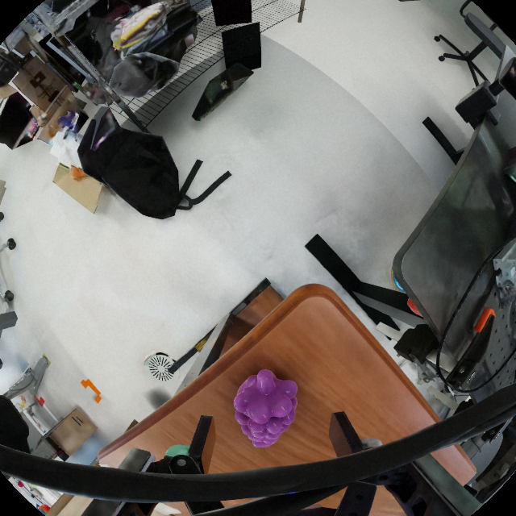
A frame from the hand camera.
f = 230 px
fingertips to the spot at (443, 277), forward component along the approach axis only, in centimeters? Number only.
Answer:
7
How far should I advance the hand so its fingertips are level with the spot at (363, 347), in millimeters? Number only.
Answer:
30
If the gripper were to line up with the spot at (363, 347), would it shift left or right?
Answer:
right
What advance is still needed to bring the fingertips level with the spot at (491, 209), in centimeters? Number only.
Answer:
7
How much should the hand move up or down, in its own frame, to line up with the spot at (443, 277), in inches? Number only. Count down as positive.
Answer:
-3
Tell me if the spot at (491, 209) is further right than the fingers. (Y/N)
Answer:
Y.
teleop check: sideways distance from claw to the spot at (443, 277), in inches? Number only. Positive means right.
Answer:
8
